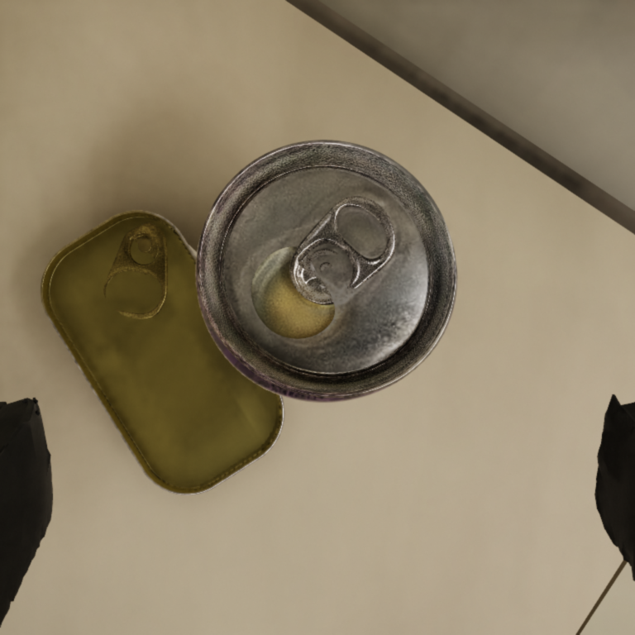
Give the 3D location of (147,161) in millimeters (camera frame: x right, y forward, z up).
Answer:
(-73, 306, 67)

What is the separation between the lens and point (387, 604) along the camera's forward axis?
0.30 meters

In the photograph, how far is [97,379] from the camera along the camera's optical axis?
0.25 metres

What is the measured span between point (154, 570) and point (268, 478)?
0.06 m

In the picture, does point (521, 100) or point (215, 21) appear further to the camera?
point (215, 21)

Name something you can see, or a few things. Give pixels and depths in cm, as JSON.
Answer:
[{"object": "drink can", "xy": [373, 283], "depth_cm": 14.9}, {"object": "rectangular tin", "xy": [97, 298], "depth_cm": 25.5}]

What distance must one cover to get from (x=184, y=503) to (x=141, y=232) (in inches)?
4.60

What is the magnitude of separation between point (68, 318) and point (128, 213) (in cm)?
4.3

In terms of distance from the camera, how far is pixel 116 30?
0.31 metres

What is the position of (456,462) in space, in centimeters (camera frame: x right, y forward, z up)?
(5.9, 30.0, -6.1)

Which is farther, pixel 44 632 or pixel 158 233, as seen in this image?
pixel 44 632

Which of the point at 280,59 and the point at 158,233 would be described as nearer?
the point at 158,233

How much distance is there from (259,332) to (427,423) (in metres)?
0.17

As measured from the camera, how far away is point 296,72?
308 mm

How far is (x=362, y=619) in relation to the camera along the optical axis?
29.6 centimetres

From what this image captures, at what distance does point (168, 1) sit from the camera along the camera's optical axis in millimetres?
310

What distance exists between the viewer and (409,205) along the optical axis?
0.499 feet

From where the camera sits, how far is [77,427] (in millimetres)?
300
